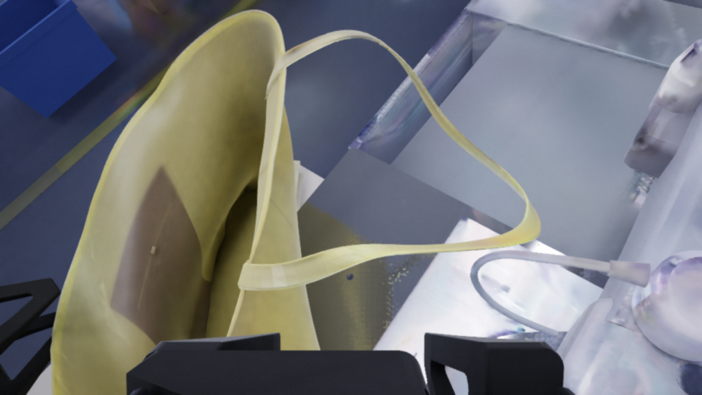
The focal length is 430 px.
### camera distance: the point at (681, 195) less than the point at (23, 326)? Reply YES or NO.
YES

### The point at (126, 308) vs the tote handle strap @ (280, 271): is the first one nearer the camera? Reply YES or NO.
NO

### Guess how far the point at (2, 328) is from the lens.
Roughly 11.1 in from the viewpoint.

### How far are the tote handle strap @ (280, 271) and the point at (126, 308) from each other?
Roughly 7.8 in.

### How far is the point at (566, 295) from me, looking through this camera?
About 18.8 in from the camera.

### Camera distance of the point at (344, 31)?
About 14.6 in.

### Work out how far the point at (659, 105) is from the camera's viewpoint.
Looks like 12.8 in.

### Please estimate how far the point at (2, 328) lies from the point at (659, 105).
approx 19.2 in

